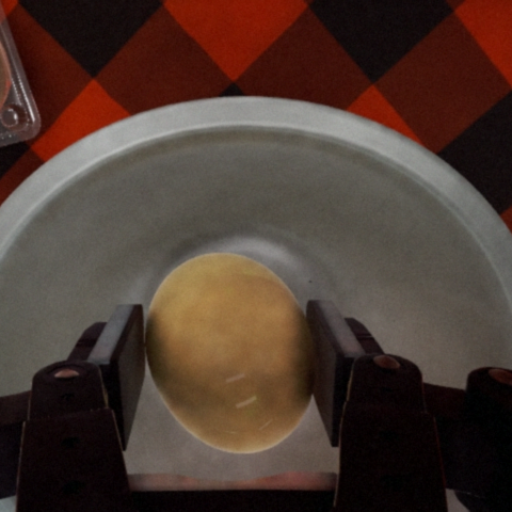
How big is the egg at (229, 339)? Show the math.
Real span ≈ 5.1 cm
Edge pixels: (229, 253), (229, 452)
Span in the image = 452 − 253 = 199 px
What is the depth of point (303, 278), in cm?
23.2
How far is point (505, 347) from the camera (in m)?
0.17
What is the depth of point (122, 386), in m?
0.11
